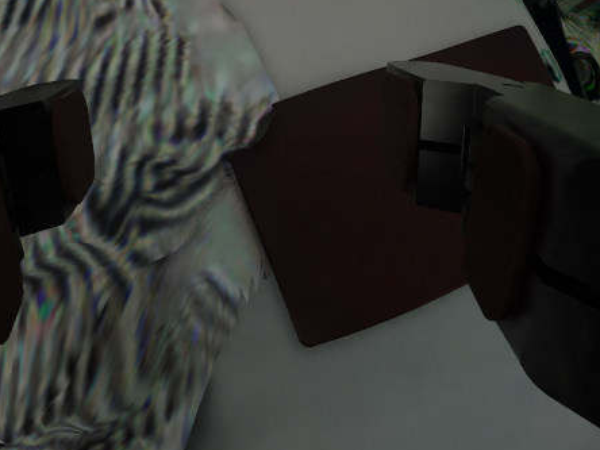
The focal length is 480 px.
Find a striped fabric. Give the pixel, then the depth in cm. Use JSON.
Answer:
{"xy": [180, 358], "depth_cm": 25.4}

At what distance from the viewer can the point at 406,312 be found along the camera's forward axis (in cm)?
27.7

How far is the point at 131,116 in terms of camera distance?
249 millimetres

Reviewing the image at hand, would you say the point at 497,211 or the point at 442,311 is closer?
the point at 497,211

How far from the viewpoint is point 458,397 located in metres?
0.286

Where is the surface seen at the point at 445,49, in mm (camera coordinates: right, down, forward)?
(100, -116, 295)

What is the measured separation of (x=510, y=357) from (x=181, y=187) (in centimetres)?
24.0

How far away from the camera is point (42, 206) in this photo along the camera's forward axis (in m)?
0.107

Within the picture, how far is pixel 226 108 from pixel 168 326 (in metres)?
0.126

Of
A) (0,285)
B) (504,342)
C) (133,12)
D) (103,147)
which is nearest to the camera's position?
(0,285)

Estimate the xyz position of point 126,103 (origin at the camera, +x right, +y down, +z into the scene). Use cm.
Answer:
(-9.9, -7.0, 25.5)

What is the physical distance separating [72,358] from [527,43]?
1.174ft

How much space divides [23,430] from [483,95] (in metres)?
0.220

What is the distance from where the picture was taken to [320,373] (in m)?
0.270

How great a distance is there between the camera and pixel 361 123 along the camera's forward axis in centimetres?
27.9

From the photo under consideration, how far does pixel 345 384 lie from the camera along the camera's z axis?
0.272 m

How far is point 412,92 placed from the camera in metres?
0.115

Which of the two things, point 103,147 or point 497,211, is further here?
point 103,147
